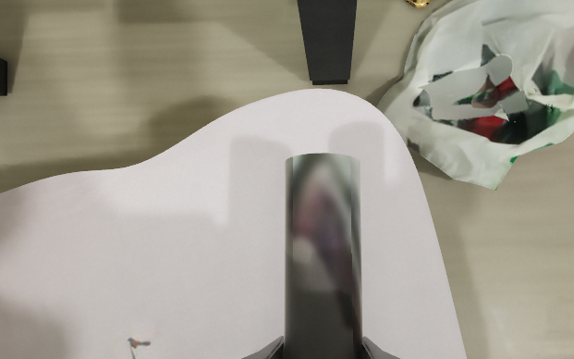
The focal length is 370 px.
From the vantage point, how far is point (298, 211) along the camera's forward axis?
14.5 cm

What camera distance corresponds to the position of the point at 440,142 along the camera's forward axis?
0.422 m

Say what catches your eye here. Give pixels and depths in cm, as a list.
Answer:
- pipe [313, 236]: 14.0 cm

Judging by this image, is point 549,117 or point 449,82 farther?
point 449,82

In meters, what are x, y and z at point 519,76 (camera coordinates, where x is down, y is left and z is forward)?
(-0.124, -0.282, 0.427)

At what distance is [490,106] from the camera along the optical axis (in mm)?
472

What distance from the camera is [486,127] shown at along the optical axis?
437 millimetres

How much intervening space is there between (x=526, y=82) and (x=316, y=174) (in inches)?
15.78

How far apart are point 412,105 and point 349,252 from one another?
1.141 feet

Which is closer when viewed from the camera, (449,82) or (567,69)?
(567,69)

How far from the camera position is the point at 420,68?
0.473 m

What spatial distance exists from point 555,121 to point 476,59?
0.416 feet

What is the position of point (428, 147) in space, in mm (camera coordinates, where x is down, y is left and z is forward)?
(-37, -167, 420)

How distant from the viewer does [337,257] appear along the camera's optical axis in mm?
138

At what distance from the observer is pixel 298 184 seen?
5.81 inches

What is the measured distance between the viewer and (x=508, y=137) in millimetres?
422
